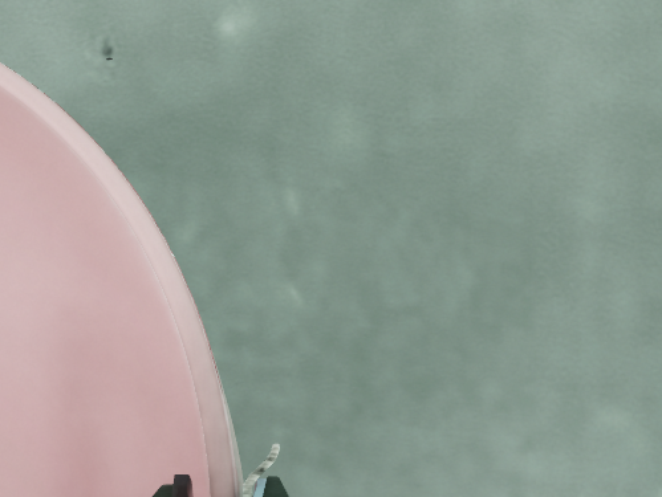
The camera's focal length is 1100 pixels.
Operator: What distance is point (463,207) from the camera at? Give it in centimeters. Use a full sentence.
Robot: Point (463,207) has a depth from the camera of 30.1 cm.
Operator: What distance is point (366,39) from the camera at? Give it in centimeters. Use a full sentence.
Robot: Point (366,39) has a depth from the camera of 32.4 cm.
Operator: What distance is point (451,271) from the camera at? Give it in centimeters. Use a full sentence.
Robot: Point (451,271) has a depth from the camera of 29.4 cm.
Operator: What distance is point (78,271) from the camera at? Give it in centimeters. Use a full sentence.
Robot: Point (78,271) has a depth from the camera of 16.2 cm.
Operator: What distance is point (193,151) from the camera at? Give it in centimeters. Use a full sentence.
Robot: Point (193,151) has a depth from the camera of 31.4 cm.
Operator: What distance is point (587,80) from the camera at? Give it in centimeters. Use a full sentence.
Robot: Point (587,80) has a depth from the camera of 31.3 cm.
